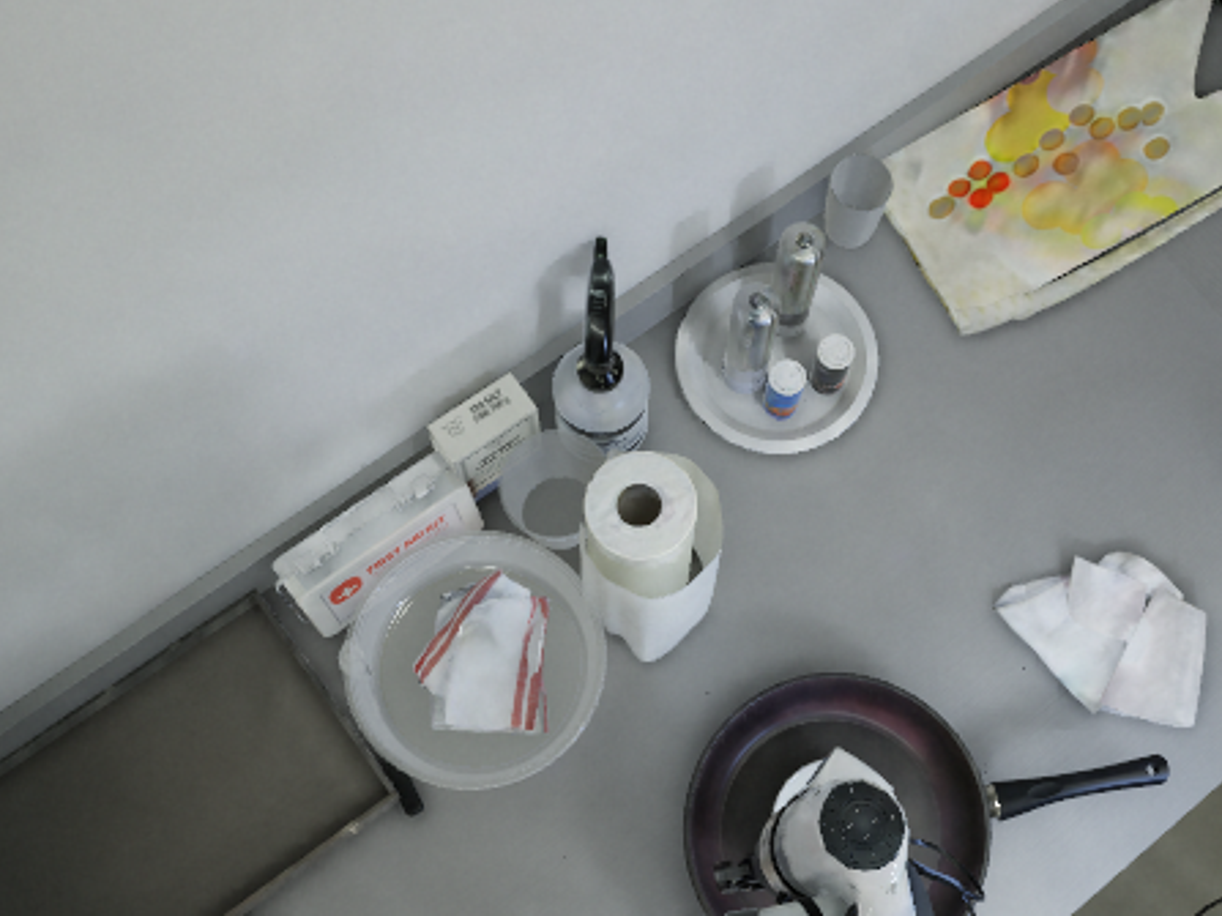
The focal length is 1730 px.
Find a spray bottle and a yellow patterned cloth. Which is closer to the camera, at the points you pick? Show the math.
Spray bottle: pixel (605, 375), depth ≈ 174.1 cm
Yellow patterned cloth: pixel (1149, 138), depth ≈ 210.4 cm
Compare the depths: 174.1 < 210.4
Closer: spray bottle
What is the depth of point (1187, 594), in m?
1.924
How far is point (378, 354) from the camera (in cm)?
156.2
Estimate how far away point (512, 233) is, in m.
1.543
